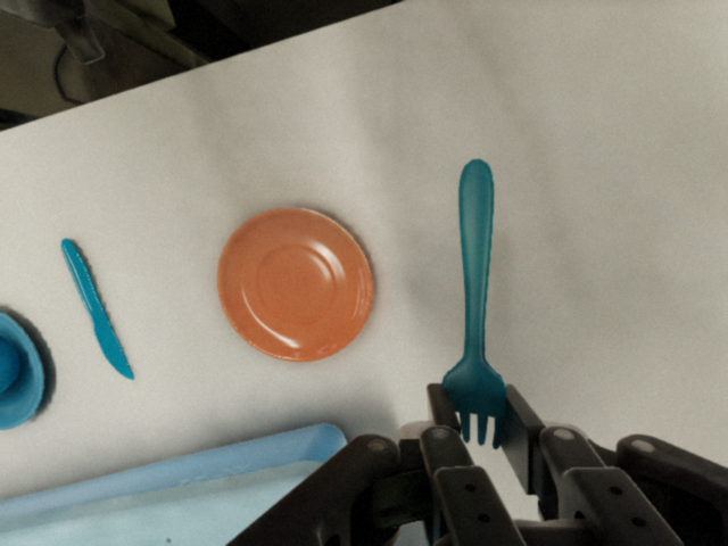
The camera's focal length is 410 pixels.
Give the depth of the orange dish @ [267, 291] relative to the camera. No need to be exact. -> 0.27 meters
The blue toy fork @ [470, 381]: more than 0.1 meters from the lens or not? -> Yes
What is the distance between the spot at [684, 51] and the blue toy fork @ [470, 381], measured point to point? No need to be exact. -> 0.21 meters
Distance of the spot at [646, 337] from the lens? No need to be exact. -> 0.24 meters
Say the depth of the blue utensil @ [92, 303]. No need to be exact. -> 0.29 meters
